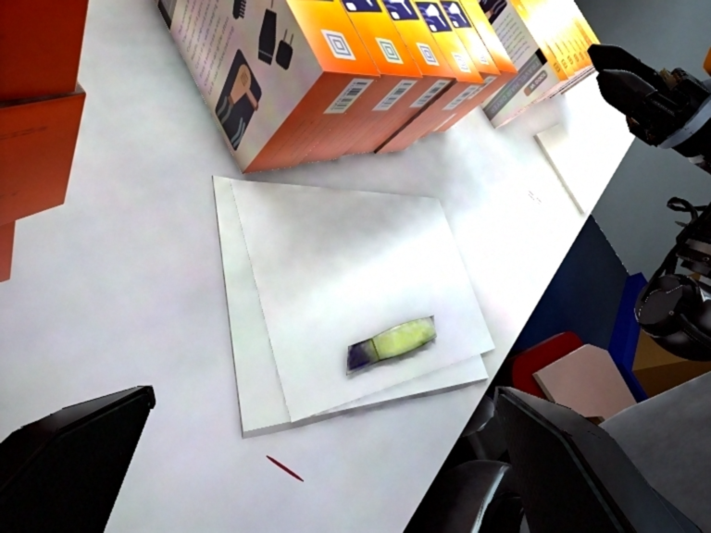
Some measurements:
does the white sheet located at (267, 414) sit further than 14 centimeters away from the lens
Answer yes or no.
Yes.
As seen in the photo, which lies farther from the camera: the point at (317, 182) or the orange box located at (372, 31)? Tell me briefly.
Looks like the point at (317, 182).
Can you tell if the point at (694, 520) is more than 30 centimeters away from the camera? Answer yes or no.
No.
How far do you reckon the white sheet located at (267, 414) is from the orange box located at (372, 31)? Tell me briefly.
About 26.7 centimeters, straight-line.
